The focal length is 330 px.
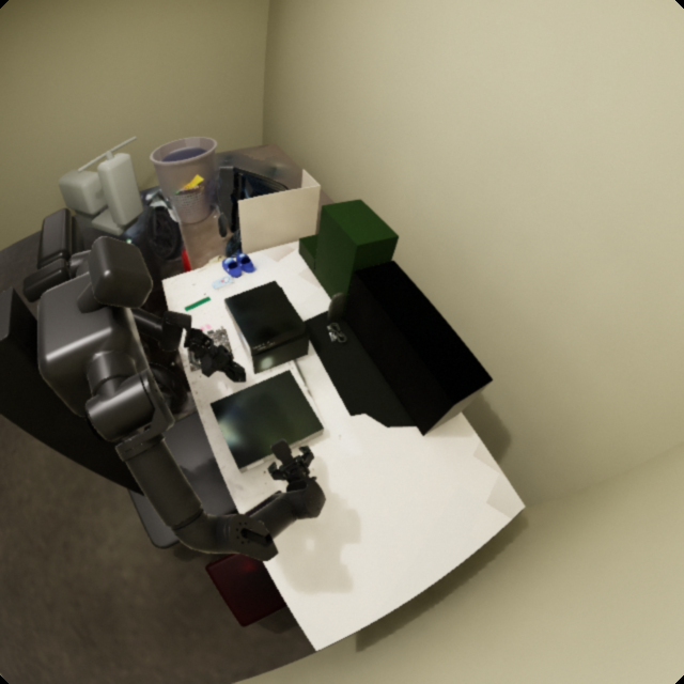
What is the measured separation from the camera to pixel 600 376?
1137 mm

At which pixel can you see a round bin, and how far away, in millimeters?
(177,187), 1678 millimeters

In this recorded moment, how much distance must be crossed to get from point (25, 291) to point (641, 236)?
112.32 inches

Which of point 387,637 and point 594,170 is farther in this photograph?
point 387,637

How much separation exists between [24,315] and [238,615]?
1.302 m

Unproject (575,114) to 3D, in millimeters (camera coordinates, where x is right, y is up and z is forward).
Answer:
(890, 866, 816)

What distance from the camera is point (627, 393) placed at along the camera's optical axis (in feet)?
3.340

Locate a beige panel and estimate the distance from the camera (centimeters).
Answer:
[270, 215], 159.9 centimeters

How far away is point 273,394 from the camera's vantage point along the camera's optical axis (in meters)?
1.171

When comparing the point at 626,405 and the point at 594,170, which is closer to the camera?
the point at 594,170

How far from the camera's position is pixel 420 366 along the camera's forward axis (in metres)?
1.090

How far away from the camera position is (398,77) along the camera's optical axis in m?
1.487

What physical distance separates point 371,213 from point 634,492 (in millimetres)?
1618

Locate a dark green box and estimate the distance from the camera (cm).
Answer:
(359, 247), 119.8 cm

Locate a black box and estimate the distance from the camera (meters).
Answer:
(433,376), 1.043 meters

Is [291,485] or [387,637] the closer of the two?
[291,485]

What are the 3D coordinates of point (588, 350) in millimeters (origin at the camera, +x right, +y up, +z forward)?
(1082, -35, 1166)

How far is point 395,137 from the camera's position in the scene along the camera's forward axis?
1746mm

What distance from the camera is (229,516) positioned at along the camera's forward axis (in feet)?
1.706

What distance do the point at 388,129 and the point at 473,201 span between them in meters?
0.792

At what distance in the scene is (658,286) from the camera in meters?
0.792
